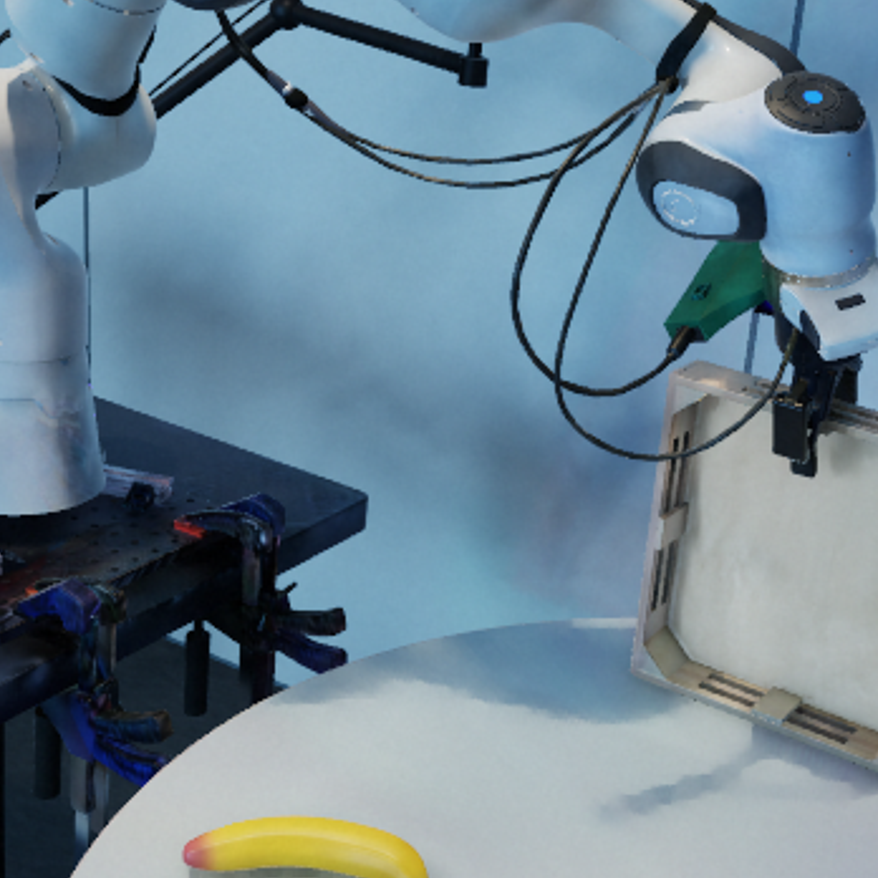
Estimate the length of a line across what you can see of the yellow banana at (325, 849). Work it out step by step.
True size ≈ 16.0 cm
Endpoints: (197, 836), (421, 860)
Size in the image = √((421 − 197)² + (860 − 836)²) = 225 px
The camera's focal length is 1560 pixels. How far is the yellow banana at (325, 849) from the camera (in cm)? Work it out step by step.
Depth = focal length × true size / size in the image = 1560 × 16.0 / 225 = 110.9 cm
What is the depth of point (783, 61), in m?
1.196
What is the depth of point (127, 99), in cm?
131.4
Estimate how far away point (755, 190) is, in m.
1.116
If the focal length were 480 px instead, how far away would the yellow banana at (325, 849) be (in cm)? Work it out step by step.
Depth = focal length × true size / size in the image = 480 × 16.0 / 225 = 34.1 cm
